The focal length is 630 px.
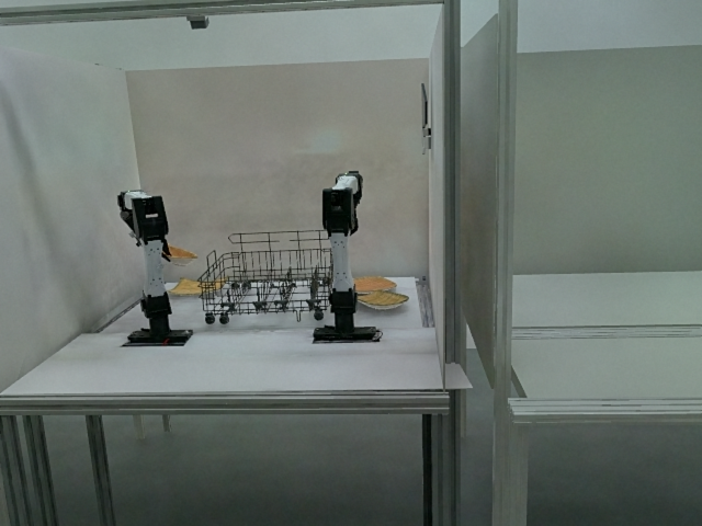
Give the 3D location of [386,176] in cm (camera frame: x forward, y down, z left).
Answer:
(272.1, -36.9, -15.3)

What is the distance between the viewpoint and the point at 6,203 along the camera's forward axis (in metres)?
1.762

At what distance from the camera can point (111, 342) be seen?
2.069 m

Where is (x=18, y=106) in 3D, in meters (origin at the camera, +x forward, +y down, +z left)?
(1.847, -0.455, 0.969)

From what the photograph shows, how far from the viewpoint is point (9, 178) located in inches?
70.25

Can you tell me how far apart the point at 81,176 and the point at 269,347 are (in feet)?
3.079

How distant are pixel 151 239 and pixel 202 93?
959 mm

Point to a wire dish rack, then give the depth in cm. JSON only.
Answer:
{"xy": [231, 308], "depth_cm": 219.1}

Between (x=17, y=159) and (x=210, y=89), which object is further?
(x=210, y=89)

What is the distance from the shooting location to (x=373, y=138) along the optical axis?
2.688 m

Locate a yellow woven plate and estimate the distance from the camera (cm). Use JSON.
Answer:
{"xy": [392, 300], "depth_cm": 236.1}

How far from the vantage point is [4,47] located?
1794 millimetres

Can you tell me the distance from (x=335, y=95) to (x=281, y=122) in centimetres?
25.4

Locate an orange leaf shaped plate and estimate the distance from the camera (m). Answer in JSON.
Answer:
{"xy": [174, 260], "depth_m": 2.219}

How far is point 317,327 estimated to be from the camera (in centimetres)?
214.4

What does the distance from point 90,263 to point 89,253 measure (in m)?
0.035

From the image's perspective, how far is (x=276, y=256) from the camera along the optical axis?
283.1 cm

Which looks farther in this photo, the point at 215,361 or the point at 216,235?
the point at 216,235

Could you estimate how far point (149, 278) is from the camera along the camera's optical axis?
2016 mm
